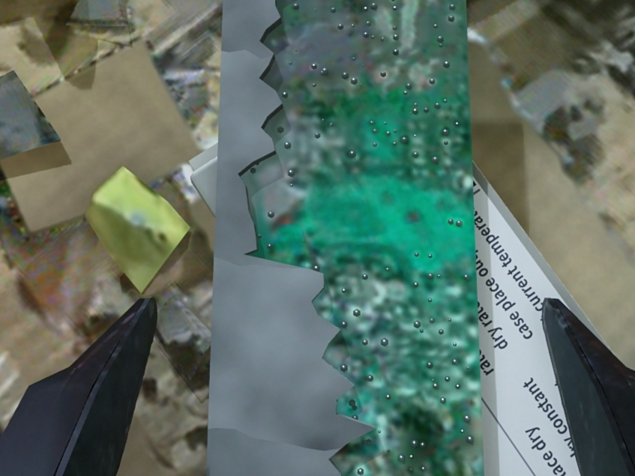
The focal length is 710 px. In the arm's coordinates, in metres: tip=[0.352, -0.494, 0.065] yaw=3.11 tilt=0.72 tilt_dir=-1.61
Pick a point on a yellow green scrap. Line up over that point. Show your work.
Yellow green scrap: at (142, 232)
Going straight down, the gripper lands at: (349, 287)
Offset right in the image ≈ -0.060 m
Offset up in the image ≈ 0.018 m
Image right, in the arm's axes = (cos(yaw), sin(yaw)) = (cos(3.11), sin(3.11)) = (-1.000, 0.032)
Image up, in the arm's axes = (-sin(yaw), cos(yaw)) = (-0.032, -1.000)
Move = offset right × image right + offset up × image up = -0.060 × (-1.000, 0.032) + 0.018 × (-0.032, -1.000) = (0.059, -0.020) m
Target = tip + move = (0.352, -0.494) + (0.059, -0.020) = (0.411, -0.514) m
Length of the move = √(0.059² + (-0.020)²) = 0.062 m
Lined up to begin with (within 0.02 m)? 0.062 ≥ 0.02, so no
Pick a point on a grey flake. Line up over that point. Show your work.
Grey flake: at (88, 7)
Going straight down, the gripper lands at: (349, 287)
Offset right in the image ≈ -0.080 m
Offset up in the image ≈ 0.088 m
Image right, in the arm's axes = (cos(yaw), sin(yaw)) = (cos(3.11), sin(3.11)) = (-1.000, 0.032)
Image up, in the arm's axes = (-sin(yaw), cos(yaw)) = (-0.032, -1.000)
Move = offset right × image right + offset up × image up = -0.080 × (-1.000, 0.032) + 0.088 × (-0.032, -1.000) = (0.077, -0.091) m
Target = tip + move = (0.352, -0.494) + (0.077, -0.091) = (0.429, -0.585) m
Length of the move = √(0.077² + (-0.091)²) = 0.119 m
Lined up to begin with (within 0.02 m)? 0.119 ≥ 0.02, so no
